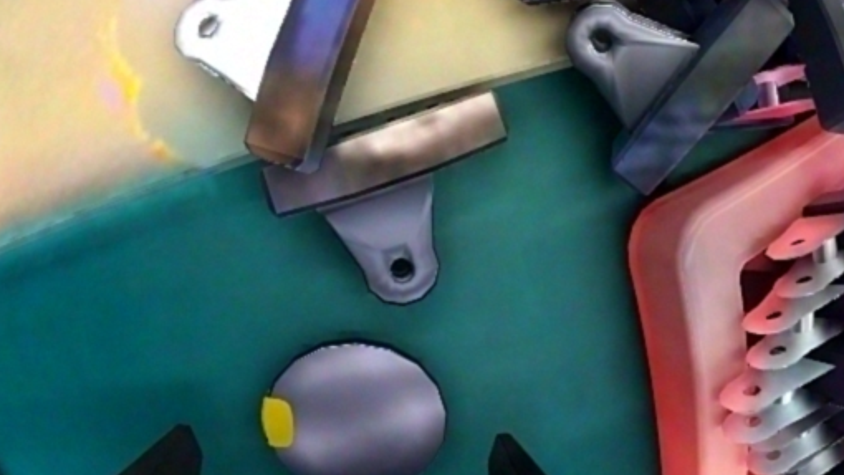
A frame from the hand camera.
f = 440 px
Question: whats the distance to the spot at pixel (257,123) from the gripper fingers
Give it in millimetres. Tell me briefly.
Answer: About 78 millimetres straight-line.

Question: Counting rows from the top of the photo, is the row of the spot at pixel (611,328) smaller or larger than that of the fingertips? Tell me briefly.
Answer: The row number is smaller for the spot at pixel (611,328).

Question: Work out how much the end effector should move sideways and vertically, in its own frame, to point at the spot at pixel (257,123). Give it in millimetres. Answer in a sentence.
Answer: To line the gripper up with the spot at pixel (257,123) in its own frame, it should move 16 millimetres left and 72 millimetres up.

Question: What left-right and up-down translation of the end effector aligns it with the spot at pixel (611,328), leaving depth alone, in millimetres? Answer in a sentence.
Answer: 80 millimetres right and 8 millimetres up should do it.

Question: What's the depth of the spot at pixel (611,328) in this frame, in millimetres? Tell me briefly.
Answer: 118 millimetres from the camera.

